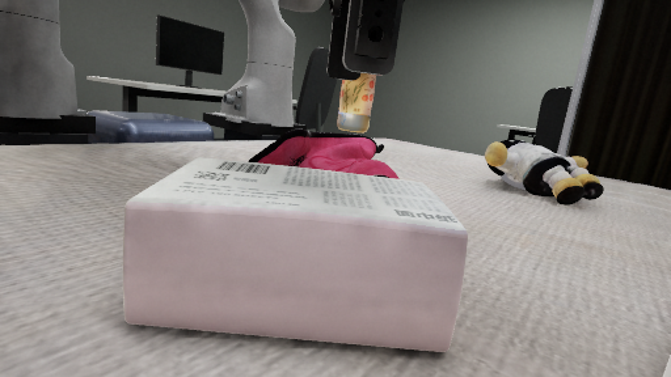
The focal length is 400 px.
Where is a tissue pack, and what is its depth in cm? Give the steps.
Pixel: (182, 266)
Opposite edges: (123, 236), (464, 267)
Span in the image = sqrt((464 - 123)**2 + (267 - 236)**2) = 342 px
Actual span ~ 13.4 cm
Distance from the camera = focal length * actual span / span in the image = 400 * 13.4 / 342 = 15.7 cm
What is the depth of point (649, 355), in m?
0.19
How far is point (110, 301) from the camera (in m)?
0.18
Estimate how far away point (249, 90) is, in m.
0.93
